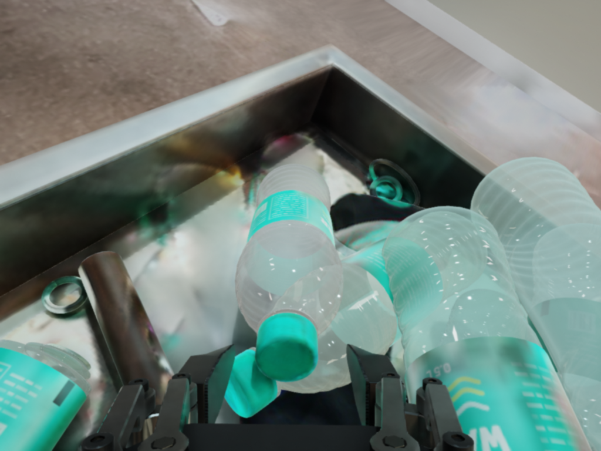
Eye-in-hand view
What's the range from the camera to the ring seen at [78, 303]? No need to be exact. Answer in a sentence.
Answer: The camera is 28cm from the ring seen at [78, 303].
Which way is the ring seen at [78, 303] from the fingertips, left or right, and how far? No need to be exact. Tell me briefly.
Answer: About 15cm left, I think.
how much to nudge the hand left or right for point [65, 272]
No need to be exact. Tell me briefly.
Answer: 17cm left.
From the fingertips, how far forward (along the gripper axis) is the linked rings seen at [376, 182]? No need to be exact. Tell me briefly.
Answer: The linked rings seen at [376, 182]: 25cm.
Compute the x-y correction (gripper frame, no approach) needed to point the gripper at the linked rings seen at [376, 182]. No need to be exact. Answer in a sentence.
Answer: To line the gripper up with the linked rings seen at [376, 182] in its own frame, it should move 9cm right and 10cm up.
